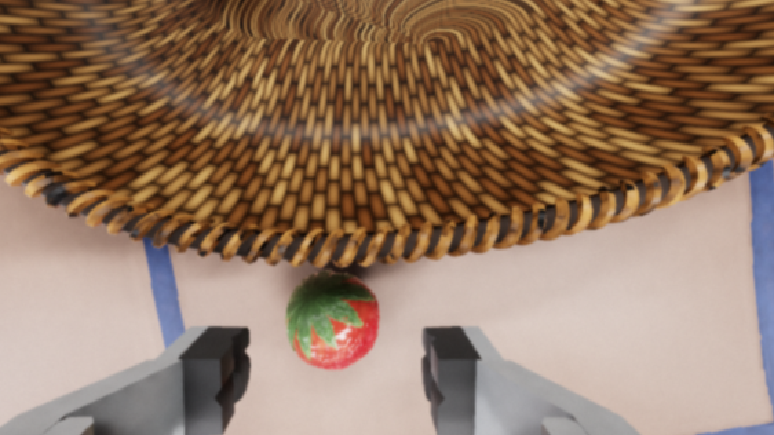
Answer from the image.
Approach-axis distance from fingertips to the red strawberry located at (335,311), please. Measure in centimeters.
0.7 centimeters.

How far must you still advance to be level with pixel (91,119) (centimeters)?
1.3 centimeters.

teleop check: sideways distance from claw to pixel (91,119) (centimeters)?
7.7 centimeters left.

how far is pixel (81,229) away from the gripper tips
Measure in centimeters.
11.3 centimeters.

